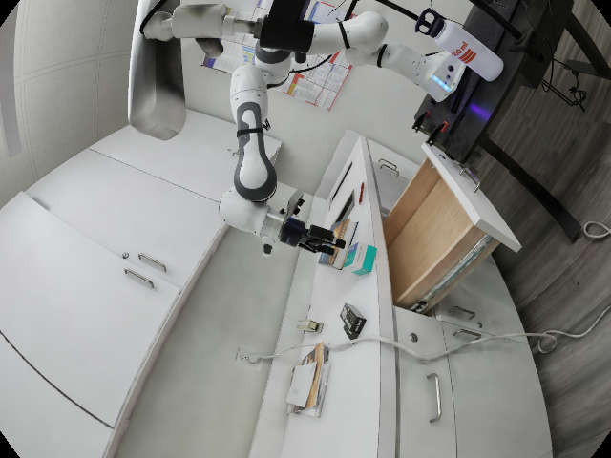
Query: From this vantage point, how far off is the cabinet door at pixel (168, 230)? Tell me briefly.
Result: 80.8cm from the camera.
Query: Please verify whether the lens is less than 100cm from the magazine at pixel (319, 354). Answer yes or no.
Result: Yes.
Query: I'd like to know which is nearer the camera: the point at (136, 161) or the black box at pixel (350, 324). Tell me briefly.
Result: The black box at pixel (350, 324), it seems.
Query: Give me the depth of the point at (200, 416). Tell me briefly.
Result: Depth: 66.0cm.
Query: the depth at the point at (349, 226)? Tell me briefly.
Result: Its depth is about 93.3cm.
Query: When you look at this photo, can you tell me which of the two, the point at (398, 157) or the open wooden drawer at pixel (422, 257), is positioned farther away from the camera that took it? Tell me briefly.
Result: Probably the point at (398, 157).
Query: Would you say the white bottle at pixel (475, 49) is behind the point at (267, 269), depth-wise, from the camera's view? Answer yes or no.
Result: No.
